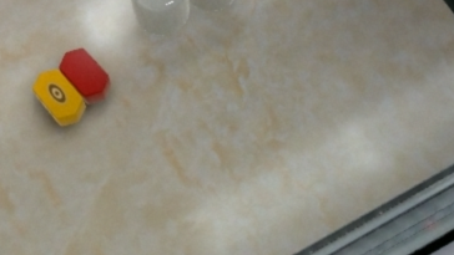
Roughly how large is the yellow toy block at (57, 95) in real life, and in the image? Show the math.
True span ≈ 7.1 cm
Opposite edges: (40, 73), (78, 120)
Span in pixels = √((78 − 40)² + (120 − 73)²) = 60 px
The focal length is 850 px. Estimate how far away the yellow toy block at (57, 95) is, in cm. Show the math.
Distance from the camera = focal length × true span / span in pixels = 850 × 7.1 / 60 = 100.6 cm
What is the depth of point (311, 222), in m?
0.934
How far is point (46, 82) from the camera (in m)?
0.994
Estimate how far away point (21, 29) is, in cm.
106.0
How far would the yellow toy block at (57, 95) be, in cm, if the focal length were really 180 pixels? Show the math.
Distance from the camera = focal length × true span / span in pixels = 180 × 7.1 / 60 = 21.3 cm
